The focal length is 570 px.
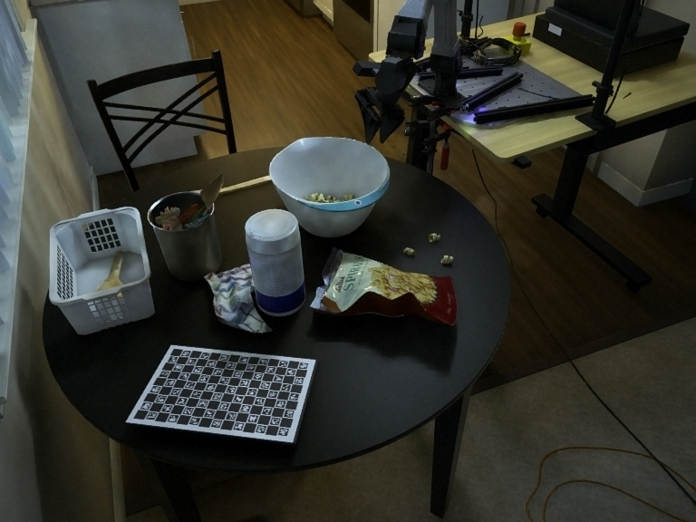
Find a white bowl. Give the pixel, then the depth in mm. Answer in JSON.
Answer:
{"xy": [292, 169], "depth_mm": 1465}

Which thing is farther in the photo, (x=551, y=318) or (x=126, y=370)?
(x=551, y=318)

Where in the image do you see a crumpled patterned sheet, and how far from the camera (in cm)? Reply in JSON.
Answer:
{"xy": [237, 306], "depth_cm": 122.0}

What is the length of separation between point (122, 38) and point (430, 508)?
7.845 feet

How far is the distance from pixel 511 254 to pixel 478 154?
846mm

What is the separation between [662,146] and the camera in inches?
101.23

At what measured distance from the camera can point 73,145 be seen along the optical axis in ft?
8.800

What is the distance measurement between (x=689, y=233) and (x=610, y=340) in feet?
2.832

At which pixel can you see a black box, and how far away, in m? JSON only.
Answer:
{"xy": [544, 28], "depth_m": 1.936}

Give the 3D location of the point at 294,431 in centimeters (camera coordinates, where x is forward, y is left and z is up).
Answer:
(98.5, 9.3, -29.5)

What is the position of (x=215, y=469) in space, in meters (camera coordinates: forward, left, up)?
(0.970, 0.226, -0.355)

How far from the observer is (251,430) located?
98.9 cm

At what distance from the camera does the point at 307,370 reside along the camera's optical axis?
3.629ft

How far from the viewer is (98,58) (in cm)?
266.4

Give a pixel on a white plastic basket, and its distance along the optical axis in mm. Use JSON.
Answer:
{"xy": [134, 277], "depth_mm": 1324}

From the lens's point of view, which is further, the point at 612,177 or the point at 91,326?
the point at 612,177

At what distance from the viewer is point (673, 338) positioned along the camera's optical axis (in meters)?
2.141

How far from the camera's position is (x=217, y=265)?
1.328 metres

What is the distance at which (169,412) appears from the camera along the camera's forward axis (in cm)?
102.1

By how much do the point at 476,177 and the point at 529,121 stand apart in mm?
1420

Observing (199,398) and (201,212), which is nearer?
(199,398)

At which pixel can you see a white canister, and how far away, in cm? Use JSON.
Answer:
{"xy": [277, 285], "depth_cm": 115.9}
